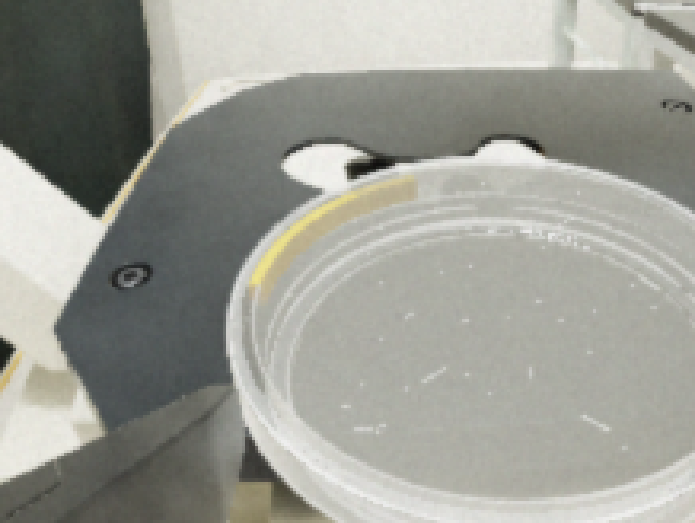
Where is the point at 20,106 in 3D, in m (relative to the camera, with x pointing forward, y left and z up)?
(0.569, 0.271, 0.126)

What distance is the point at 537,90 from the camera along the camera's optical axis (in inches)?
9.47

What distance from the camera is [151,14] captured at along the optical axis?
2.287 feet

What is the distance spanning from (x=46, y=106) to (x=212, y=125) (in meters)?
0.435

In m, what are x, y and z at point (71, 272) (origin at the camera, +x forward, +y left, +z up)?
(0.202, 0.078, -0.003)

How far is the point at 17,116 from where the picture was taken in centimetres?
56.6

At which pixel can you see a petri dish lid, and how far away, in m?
(597, 416), 0.098 m

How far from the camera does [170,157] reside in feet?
0.706

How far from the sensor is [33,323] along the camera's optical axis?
198 mm

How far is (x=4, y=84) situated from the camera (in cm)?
54.2

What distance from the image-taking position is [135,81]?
0.702 meters

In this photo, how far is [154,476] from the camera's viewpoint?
3.18 inches
